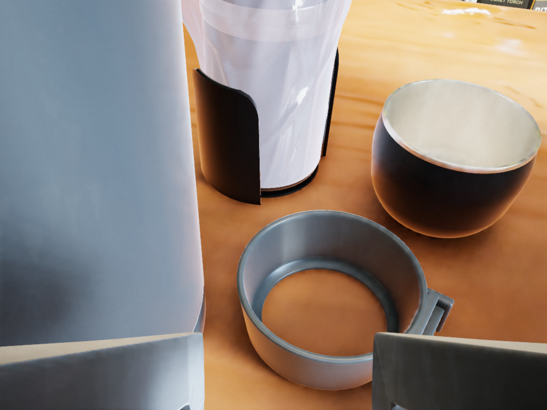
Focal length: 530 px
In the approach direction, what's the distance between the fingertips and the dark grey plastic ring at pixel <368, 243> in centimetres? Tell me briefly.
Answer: 14.6 centimeters.
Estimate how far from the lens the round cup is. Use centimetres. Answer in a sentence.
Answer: Its depth is about 29.5 centimeters.
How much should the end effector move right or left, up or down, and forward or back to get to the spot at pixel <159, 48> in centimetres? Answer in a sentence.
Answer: The spot at pixel <159, 48> is 2.8 centimeters to the left, 5.9 centimeters up and 3.7 centimeters forward.
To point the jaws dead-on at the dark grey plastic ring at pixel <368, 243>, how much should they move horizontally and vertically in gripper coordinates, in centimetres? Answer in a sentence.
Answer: In the end effector's frame, pointing the fingers straight at the dark grey plastic ring at pixel <368, 243> calls for a shift of 4.1 centimeters to the right and 1.2 centimeters down.
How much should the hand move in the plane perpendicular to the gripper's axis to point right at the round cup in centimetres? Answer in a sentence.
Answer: Correction is 9.3 centimeters to the right and 3.3 centimeters up.
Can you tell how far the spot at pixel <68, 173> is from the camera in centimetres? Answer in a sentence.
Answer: It's about 10.8 centimeters away.
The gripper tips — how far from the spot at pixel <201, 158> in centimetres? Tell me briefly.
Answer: Looks like 21.1 centimeters.
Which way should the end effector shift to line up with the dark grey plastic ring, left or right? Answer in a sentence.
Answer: Pretty sure it's right.
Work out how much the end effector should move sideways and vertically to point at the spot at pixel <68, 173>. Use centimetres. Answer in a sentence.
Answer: You'd go 4.5 centimeters to the left and 3.3 centimeters up.
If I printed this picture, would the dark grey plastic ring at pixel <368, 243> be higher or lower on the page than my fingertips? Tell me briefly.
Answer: The dark grey plastic ring at pixel <368, 243> is higher in the picture.
